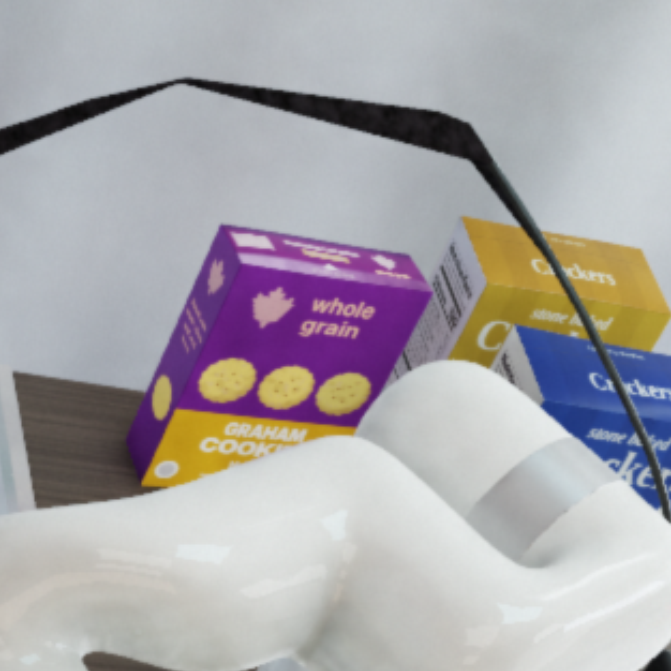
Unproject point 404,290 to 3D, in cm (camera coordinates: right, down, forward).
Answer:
(4.3, -2.8, 133.3)

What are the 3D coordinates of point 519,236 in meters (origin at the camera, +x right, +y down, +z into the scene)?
(0.120, -0.064, 1.387)

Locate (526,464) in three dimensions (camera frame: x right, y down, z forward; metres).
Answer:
(0.088, 0.060, 0.979)

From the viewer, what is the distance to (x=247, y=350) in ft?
4.353

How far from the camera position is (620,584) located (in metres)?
0.925

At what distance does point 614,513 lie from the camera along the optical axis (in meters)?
0.966

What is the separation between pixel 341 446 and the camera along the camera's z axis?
93.5 centimetres

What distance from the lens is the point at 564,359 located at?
1284 millimetres

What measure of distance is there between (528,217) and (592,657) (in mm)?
217

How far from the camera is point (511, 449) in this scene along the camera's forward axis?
0.984m

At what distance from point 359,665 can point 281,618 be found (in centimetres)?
4.2

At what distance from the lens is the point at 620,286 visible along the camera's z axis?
1385 mm

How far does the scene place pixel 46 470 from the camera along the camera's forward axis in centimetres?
135.4

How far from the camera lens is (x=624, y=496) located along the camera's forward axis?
0.980m
